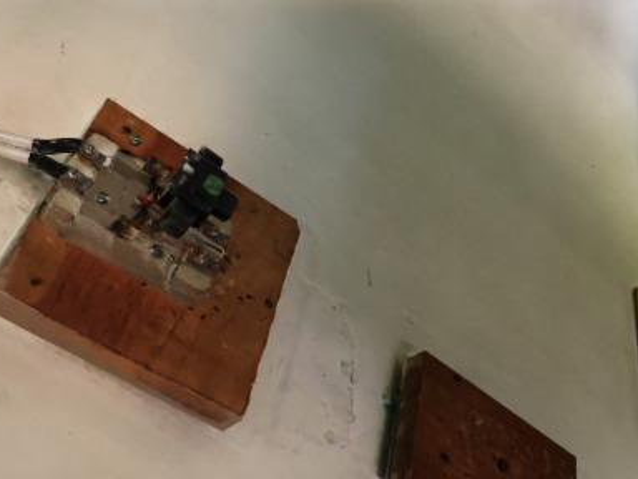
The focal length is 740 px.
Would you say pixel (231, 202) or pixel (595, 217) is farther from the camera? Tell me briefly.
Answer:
Farther: pixel (595, 217)
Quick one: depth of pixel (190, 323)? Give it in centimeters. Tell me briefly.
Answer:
Depth: 34.8cm.
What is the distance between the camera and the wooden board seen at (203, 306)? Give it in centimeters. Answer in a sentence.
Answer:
The wooden board seen at (203, 306) sits about 35.8cm away.
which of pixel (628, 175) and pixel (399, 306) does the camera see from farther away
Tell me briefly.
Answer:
Pixel (628, 175).
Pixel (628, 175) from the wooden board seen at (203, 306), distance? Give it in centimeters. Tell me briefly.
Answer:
About 60.7cm.
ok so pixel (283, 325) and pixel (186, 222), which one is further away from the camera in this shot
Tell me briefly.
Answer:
Probably pixel (283, 325).
